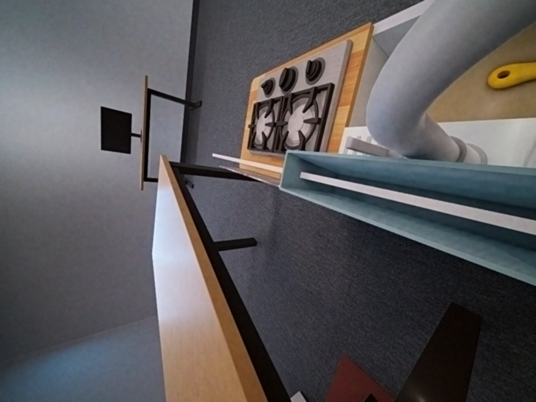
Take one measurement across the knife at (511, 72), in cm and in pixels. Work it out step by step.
Physical size ≈ 2.8 cm
Opposite edges: (509, 64), (515, 84)
Size in the image = √((515 - 509)² + (84 - 64)²) = 21 px
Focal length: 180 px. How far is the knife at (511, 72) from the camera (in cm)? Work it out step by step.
Depth = focal length × physical size / size in the image = 180 × 2.8 / 21 = 24.0 cm
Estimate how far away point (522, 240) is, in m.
0.144
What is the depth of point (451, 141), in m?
0.140
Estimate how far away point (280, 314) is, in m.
1.245
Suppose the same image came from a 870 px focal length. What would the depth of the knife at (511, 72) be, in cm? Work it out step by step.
Depth = focal length × physical size / size in the image = 870 × 2.8 / 21 = 116.0 cm
